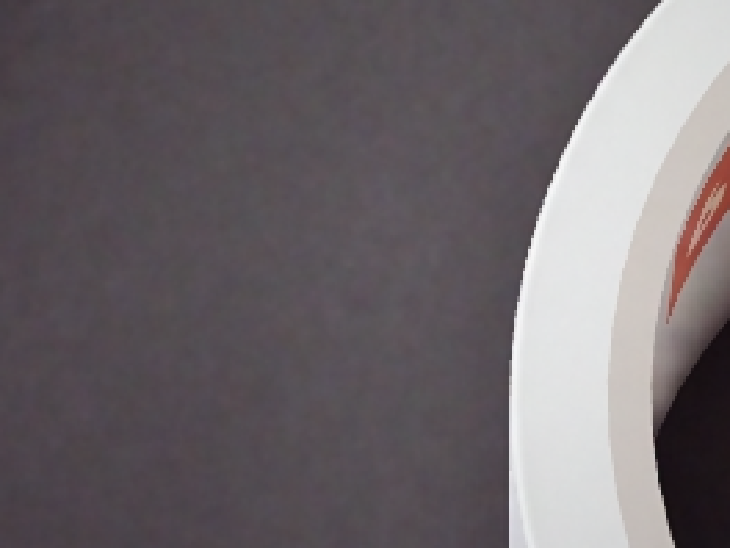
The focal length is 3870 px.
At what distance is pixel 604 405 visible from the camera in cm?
29.5

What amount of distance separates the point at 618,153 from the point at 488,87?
69 mm

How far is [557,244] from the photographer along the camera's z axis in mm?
299

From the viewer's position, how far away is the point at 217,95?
370 mm

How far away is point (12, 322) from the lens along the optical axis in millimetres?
363

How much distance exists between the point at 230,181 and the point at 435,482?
0.036 m

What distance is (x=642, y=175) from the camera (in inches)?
11.85

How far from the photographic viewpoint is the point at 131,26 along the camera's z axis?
0.373 meters

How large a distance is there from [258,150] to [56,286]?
0.076 ft

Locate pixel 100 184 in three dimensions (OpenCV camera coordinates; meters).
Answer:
(-0.025, -0.009, 0.367)

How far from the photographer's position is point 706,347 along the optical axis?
1.180 ft

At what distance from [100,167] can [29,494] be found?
0.107 feet

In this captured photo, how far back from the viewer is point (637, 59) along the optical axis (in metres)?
0.304

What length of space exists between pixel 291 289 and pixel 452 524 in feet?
0.090

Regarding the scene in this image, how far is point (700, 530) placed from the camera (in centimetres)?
35.4

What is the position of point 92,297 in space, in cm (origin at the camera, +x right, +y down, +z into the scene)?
(-2.6, 0.2, 36.4)

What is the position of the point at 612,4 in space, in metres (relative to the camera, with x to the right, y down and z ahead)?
(0.024, -0.026, 0.372)
